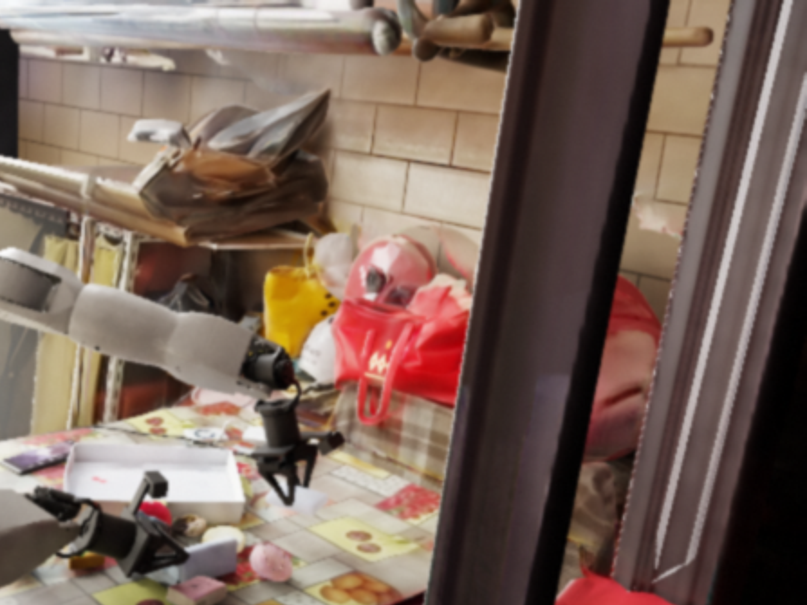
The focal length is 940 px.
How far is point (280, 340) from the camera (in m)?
2.46
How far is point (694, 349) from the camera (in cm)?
152.2
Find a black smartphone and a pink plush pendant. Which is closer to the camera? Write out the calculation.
Black smartphone: at (37, 461), depth ~ 175.4 cm
Pink plush pendant: at (271, 562), depth ~ 139.8 cm
Compare the depths: 139.8 < 175.4
Answer: pink plush pendant
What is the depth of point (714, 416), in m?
1.51
